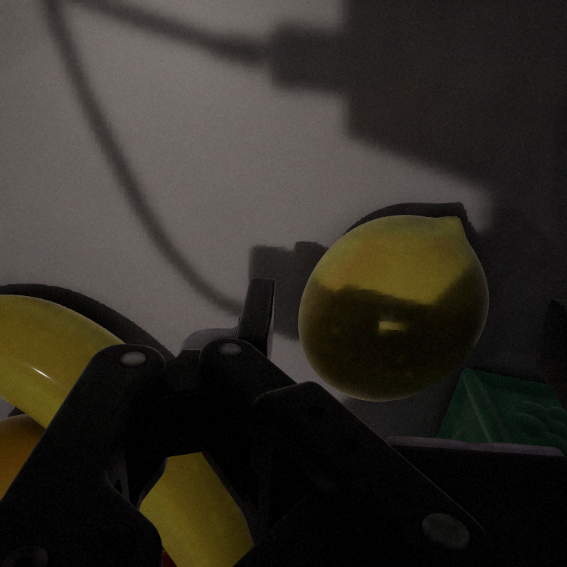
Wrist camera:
I'd like the distance from the camera to point (175, 541).
About 8.2 inches

I'd like the distance from the camera to the yellow lemon at (368, 311).
About 5.9 inches

I'd like the distance from the camera to point (176, 543).
About 8.3 inches

I'd like the distance from the camera to point (526, 77).
About 6.8 inches

